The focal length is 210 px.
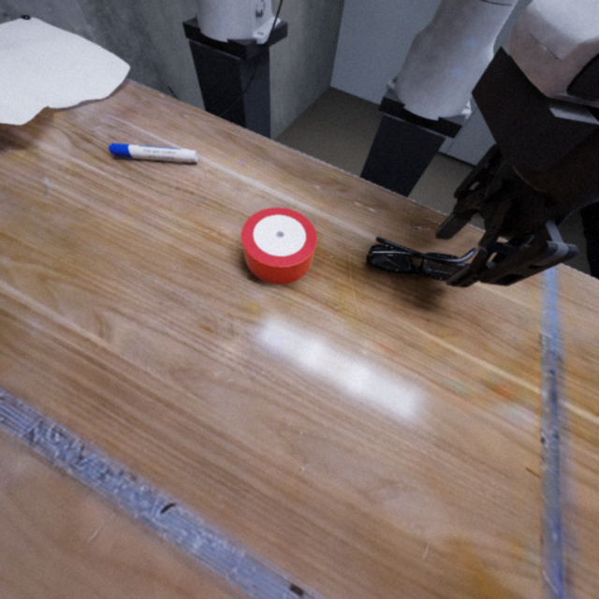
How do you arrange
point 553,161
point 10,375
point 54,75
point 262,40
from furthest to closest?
point 262,40, point 54,75, point 10,375, point 553,161

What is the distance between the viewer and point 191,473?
0.178 metres

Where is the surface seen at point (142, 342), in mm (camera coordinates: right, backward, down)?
(-158, -217, 43)

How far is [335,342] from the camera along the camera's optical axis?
0.779ft

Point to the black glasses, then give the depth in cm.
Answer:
(390, 257), 29.3 cm

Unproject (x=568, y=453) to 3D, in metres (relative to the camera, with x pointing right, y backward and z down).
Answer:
(0.268, -0.214, 0.154)

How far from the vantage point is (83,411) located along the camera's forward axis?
0.617 ft

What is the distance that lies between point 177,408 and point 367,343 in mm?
200

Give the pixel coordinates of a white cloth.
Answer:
(36,65)

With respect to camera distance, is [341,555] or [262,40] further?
[262,40]

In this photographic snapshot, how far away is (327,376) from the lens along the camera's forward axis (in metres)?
0.221

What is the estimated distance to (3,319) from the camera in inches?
8.36

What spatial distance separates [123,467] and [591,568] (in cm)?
39.7

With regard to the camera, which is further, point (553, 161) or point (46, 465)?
point (46, 465)

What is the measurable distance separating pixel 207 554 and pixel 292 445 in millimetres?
91

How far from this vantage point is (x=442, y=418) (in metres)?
0.216

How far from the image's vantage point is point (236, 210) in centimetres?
30.3

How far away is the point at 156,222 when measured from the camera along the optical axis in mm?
280

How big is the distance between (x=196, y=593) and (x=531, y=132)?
362mm
